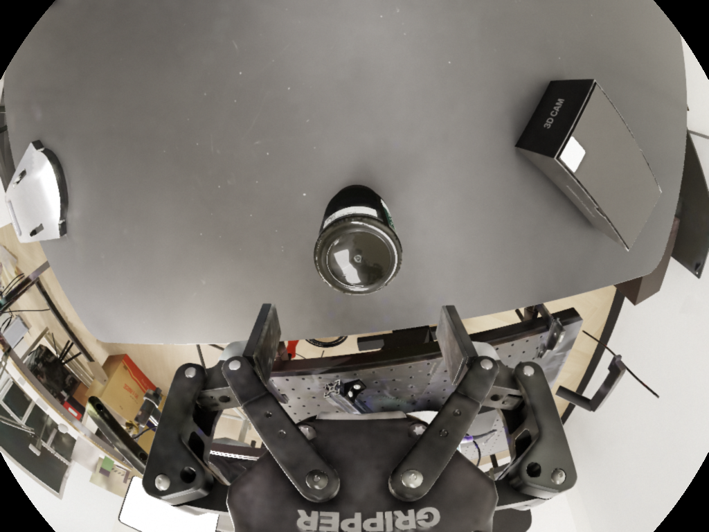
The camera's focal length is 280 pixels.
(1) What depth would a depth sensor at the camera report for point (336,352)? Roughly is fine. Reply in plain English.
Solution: Looking through the camera, point (336,352) is about 1.46 m away.
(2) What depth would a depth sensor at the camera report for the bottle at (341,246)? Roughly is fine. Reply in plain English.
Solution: Looking through the camera, the bottle at (341,246) is about 0.19 m away.
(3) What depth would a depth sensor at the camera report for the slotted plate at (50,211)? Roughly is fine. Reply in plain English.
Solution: Looking through the camera, the slotted plate at (50,211) is about 0.25 m away.
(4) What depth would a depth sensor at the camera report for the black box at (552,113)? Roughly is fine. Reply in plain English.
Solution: Looking through the camera, the black box at (552,113) is about 0.20 m away.
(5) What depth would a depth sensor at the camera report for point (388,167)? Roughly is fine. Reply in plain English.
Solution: Looking through the camera, point (388,167) is about 0.27 m away.
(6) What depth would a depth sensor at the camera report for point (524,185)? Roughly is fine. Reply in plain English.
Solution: Looking through the camera, point (524,185) is about 0.27 m away.
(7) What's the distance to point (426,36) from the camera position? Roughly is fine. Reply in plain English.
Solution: Seen from the camera, point (426,36) lies at a depth of 0.20 m.
